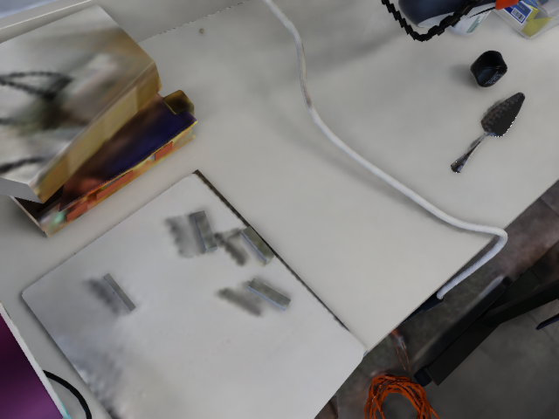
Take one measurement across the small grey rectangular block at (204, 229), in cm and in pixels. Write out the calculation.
Actual size ≈ 5.7 cm
Edges: (198, 212), (212, 251)
Size in the image = √((212 - 198)² + (251 - 212)²) = 41 px
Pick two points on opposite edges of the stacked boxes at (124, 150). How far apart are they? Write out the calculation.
Actual size ≈ 25.7 cm
Edges: (30, 217), (192, 103)
Size in the image = √((192 - 30)² + (217 - 103)²) = 198 px
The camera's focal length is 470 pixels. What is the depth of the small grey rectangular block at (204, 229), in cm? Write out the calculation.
Distance = focal length · actual size / size in the image = 470 · 5.7 / 41 = 65.3 cm
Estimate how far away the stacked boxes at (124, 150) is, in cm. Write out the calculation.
Distance = focal length · actual size / size in the image = 470 · 25.7 / 198 = 61.0 cm
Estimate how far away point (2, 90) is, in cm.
56.4
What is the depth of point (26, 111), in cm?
55.4
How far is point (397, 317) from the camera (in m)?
0.619
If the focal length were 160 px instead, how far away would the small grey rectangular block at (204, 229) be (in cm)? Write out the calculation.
Distance = focal length · actual size / size in the image = 160 · 5.7 / 41 = 22.2 cm
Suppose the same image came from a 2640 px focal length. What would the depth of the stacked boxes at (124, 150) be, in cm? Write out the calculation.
Distance = focal length · actual size / size in the image = 2640 · 25.7 / 198 = 342.7 cm
